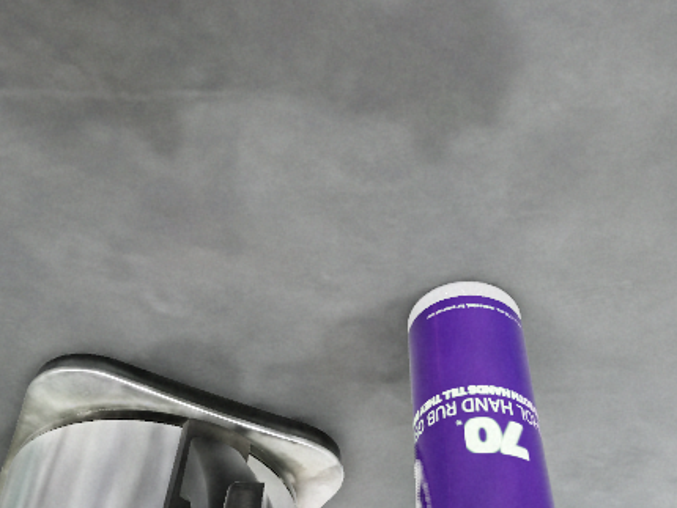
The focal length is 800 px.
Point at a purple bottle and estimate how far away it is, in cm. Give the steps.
Location: (487, 452)
Edges: (415, 489), (550, 483)
Size in pixels = √((550 - 415)² + (489 - 483)²) = 135 px
True size ≈ 4.5 cm
Distance from the camera = focal length · true size / size in pixels = 800 · 4.5 / 135 = 26.7 cm
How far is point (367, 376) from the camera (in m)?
0.375
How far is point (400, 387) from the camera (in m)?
0.379
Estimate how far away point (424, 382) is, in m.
0.302
